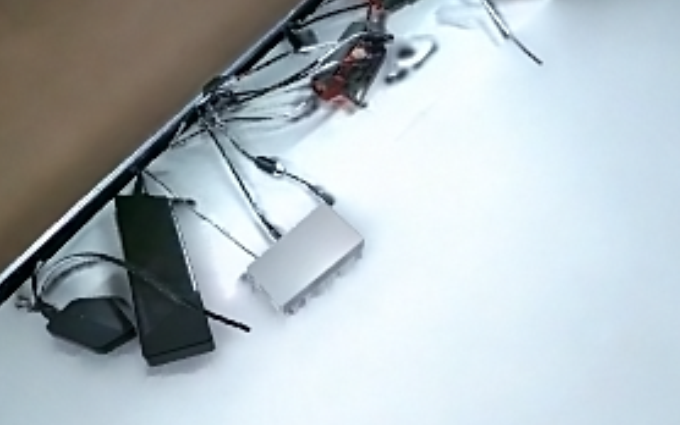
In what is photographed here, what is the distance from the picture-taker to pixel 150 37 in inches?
55.98

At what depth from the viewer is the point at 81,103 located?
1.39 metres

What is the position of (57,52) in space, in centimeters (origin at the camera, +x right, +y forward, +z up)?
(-34.0, 141.2, 19.1)

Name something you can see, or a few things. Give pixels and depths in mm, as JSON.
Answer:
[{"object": "light grey box", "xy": [289, 274], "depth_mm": 1288}, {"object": "big adapter", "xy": [179, 328], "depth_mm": 1247}, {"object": "black adapter", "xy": [91, 318], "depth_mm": 1266}]

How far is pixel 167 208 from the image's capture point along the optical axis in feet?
4.27

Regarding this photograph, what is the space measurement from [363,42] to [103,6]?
1.082ft

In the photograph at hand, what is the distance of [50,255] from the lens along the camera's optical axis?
133.4 centimetres

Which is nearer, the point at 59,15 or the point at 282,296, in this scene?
the point at 282,296

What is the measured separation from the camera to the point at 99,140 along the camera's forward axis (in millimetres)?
1368

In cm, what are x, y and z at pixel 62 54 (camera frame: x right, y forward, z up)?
(-33.4, 141.1, 18.8)

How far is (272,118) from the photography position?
1359 mm

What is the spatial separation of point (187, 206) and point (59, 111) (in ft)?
0.64

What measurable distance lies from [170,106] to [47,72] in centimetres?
15.3

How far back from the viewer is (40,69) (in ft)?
4.60

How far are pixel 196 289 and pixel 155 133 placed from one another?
217 mm

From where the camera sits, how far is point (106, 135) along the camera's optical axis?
4.498ft
